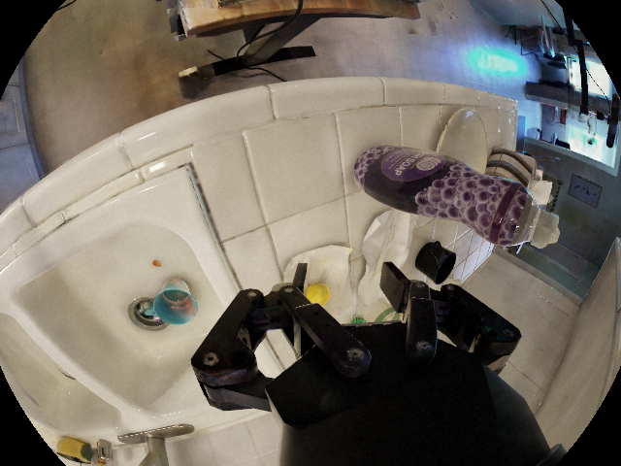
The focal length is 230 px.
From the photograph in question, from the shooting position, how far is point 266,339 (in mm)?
350

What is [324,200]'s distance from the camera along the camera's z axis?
0.956 feet

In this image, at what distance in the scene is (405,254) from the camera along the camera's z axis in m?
0.40

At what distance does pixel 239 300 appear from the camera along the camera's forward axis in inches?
4.17

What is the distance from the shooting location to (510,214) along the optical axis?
0.13m

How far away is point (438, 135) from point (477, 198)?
0.828 feet

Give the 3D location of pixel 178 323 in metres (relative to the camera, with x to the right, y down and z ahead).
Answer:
(-0.283, 0.194, 0.415)

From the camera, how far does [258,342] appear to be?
4.31 inches

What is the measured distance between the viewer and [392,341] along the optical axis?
0.271 ft

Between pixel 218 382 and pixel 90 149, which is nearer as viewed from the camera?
pixel 218 382

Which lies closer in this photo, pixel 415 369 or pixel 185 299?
pixel 415 369

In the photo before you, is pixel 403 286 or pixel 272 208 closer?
pixel 403 286

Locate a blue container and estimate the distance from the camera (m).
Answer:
[178, 306], 0.444 m

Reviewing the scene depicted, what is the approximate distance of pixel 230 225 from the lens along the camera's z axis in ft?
0.81

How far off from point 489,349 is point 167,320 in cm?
52.2

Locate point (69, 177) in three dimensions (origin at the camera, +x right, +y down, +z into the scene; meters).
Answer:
(-0.239, -0.055, 0.137)

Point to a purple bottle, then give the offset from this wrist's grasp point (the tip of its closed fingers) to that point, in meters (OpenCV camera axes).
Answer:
[479,193], offset (0.113, -0.061, -0.017)

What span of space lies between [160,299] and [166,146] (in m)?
0.36

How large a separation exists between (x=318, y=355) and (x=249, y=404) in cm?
3.1

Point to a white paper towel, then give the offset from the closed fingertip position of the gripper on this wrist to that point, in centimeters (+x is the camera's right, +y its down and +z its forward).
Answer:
(375, 246), offset (7.9, -0.8, 19.4)
